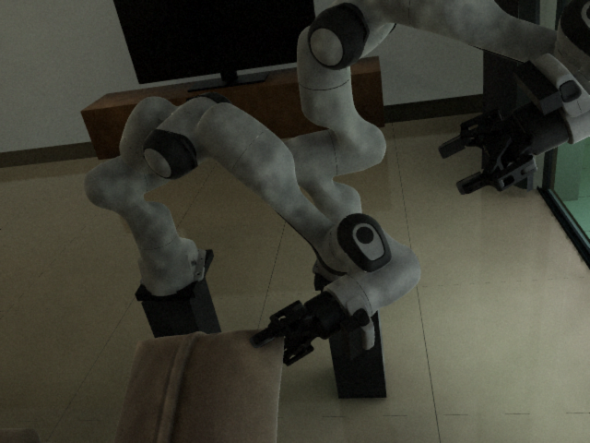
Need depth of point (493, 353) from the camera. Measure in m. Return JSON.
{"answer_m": 1.56}
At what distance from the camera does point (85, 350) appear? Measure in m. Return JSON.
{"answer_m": 1.89}
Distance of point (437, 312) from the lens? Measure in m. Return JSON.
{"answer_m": 1.76}
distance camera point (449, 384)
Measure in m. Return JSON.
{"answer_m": 1.49}
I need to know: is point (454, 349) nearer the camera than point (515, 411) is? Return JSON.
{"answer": false}
